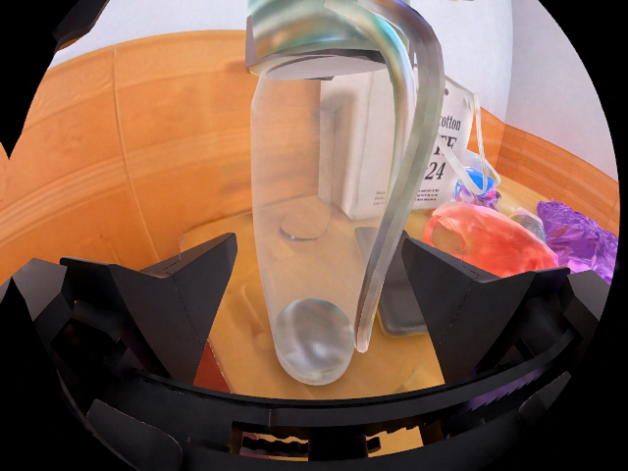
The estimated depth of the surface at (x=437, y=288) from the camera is 80 millimeters.
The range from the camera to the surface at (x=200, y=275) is 75 millimeters.
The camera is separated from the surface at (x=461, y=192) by 294 millimeters.
